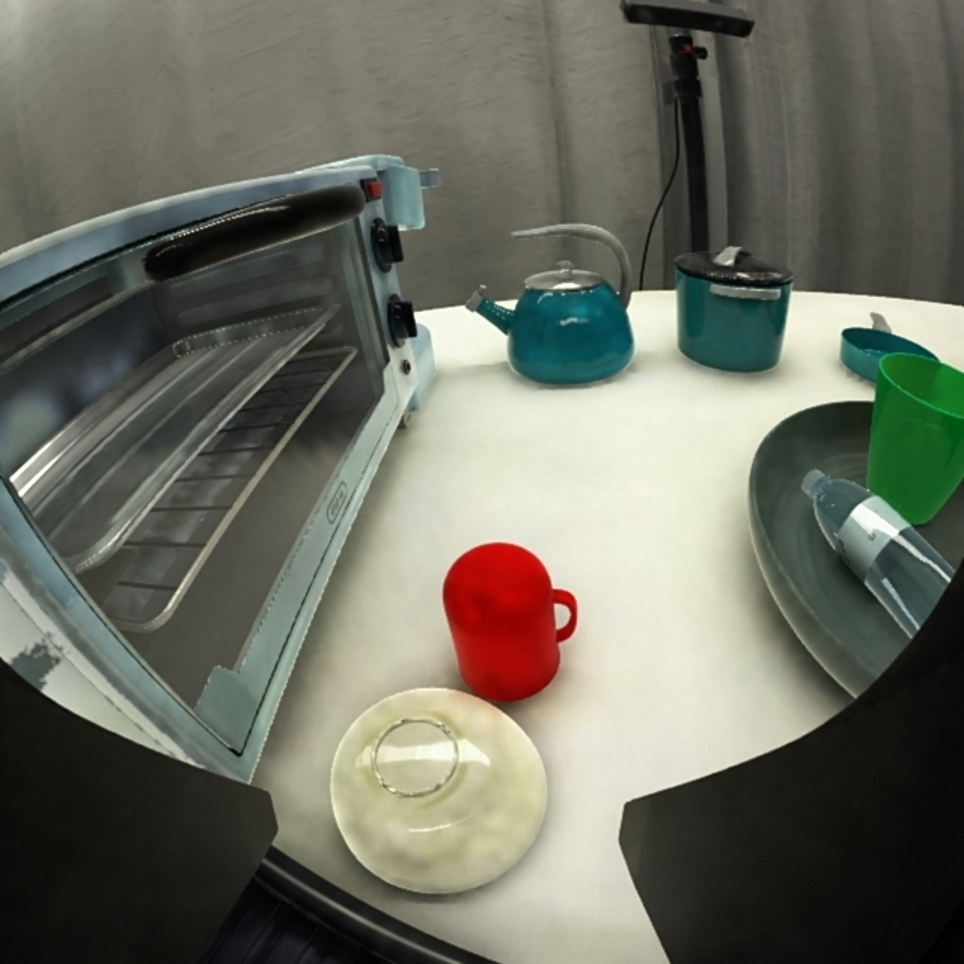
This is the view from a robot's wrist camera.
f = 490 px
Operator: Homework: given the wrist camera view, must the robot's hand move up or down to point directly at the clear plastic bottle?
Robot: up
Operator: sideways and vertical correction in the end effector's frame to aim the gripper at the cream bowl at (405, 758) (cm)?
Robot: left: 1.6, down: 1.8
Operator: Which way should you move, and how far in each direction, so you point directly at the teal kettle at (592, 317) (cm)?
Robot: right: 9.9, up: 19.8
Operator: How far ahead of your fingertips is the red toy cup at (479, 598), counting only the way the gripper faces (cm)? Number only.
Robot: 8.0
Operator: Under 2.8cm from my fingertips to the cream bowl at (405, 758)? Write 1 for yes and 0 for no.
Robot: 0
